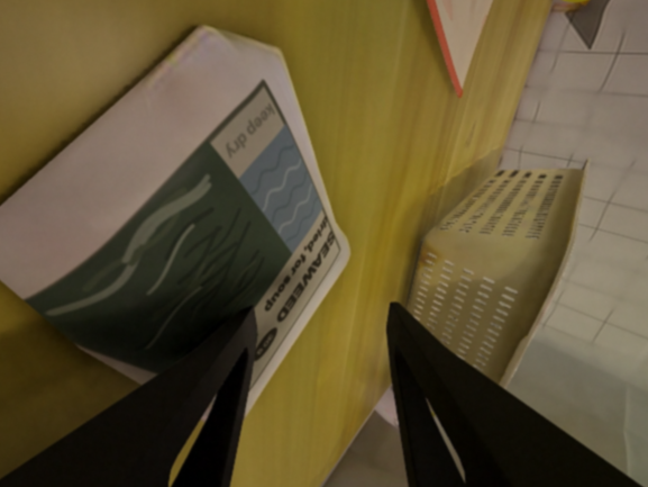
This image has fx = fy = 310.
Prompt: Pick the farther one: the white flat packet seen at (x=124, y=285) or the zipper bag seen at (x=461, y=19).
Response: the zipper bag

Prompt: camera to the white storage basket seen at (x=457, y=243) distance pls
Use centimeters.
Response: approximately 25.8 centimetres

Prompt: Measure how far the white flat packet seen at (x=124, y=285) and the zipper bag seen at (x=461, y=19) are from each other. Use centimeters.
Response: approximately 22.3 centimetres

Prompt: what's the real distance the surface at (x=440, y=384) to the white storage basket seen at (x=457, y=243)
Use centimeters.
Response: approximately 21.4 centimetres

Prompt: Range to the surface at (x=65, y=252) in centimeters?
Response: approximately 6.4 centimetres

Prompt: Find the real distance, not the image one, between the surface at (x=423, y=415) and the surface at (x=412, y=368). Use centimeters.
Response: approximately 2.0 centimetres

Prompt: Based on this photo, what's the distance between the surface at (x=341, y=219) and the surface at (x=91, y=317) in centimeters?
Response: approximately 11.5 centimetres

Prompt: Depth reading at the surface at (x=440, y=384) in centimeters?
Response: approximately 6.5 centimetres

